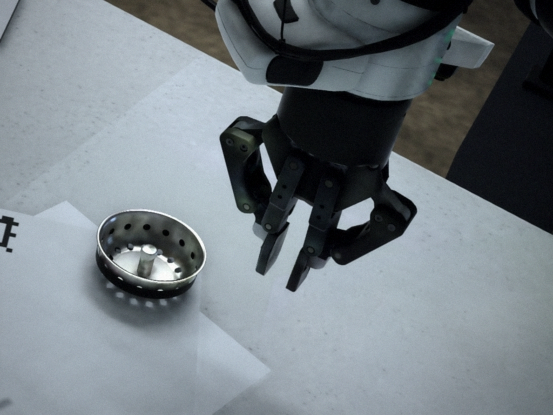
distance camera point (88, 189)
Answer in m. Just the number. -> 1.007
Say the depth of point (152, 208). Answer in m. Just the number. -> 1.012
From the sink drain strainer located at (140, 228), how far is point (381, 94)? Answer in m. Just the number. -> 0.309
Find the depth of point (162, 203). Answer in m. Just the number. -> 1.020
